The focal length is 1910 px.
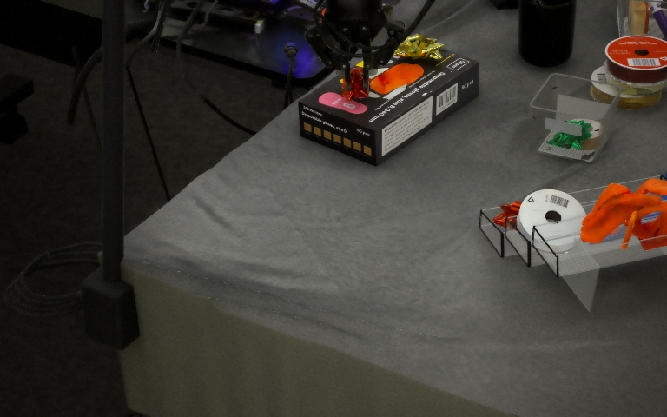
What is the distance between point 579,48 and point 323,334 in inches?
31.25

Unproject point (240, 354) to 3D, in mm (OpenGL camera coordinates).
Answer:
(-112, -176, -2297)

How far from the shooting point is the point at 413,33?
2852mm

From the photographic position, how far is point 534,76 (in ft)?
8.993

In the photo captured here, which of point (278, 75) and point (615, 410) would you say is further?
point (278, 75)

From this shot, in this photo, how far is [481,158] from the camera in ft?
8.379

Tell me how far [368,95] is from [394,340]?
1.444 feet

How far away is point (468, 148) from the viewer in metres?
2.571

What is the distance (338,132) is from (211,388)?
0.403 meters

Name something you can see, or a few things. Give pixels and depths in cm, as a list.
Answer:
- clear plastic container (551,113): 250.5 cm
- red ribbon spool (646,62): 263.0 cm
- gold bow (413,47): 263.5 cm
- crumpled orange material (608,214): 223.6 cm
- black mug (538,43): 272.9 cm

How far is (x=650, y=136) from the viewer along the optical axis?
2596 mm

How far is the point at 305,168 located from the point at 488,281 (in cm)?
34.6

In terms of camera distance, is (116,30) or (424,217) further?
(424,217)

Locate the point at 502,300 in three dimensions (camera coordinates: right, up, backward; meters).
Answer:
(0.201, -0.109, -2.280)

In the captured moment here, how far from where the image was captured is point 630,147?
2574 mm

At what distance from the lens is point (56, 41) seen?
10.363 feet

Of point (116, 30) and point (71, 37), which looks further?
point (71, 37)

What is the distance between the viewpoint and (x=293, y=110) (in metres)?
2.664
